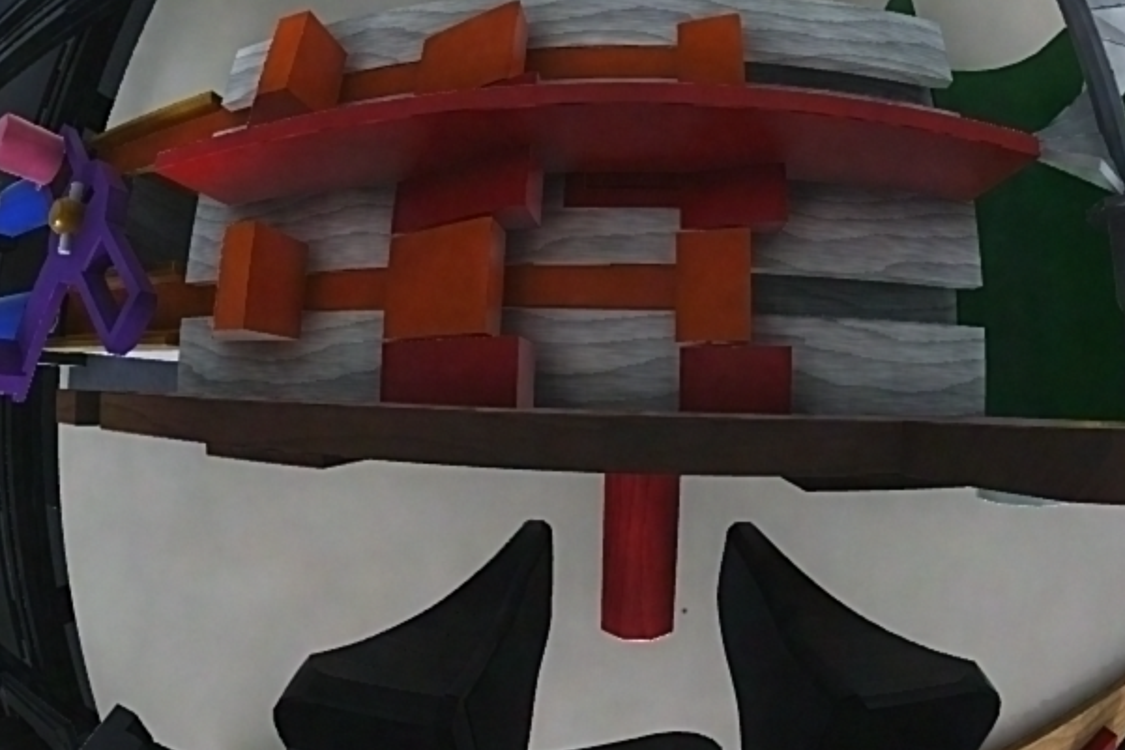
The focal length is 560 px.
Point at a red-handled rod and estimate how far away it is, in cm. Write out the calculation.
Position in the image: (648, 612)
Edge pixels: (602, 556), (677, 559)
Span in pixels = √((677 - 602)² + (559 - 556)²) = 75 px
True span ≈ 1.6 cm
Distance = focal length × true span / span in pixels = 560 × 1.6 / 75 = 11.9 cm
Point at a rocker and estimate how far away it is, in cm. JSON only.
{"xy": [98, 253], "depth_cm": 9.6}
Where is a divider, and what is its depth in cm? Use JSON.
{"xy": [729, 150], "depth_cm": 8.7}
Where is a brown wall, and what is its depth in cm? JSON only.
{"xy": [1101, 466], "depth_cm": 3.7}
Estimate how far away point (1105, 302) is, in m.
0.113
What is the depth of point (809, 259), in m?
0.097
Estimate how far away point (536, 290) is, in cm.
9.9
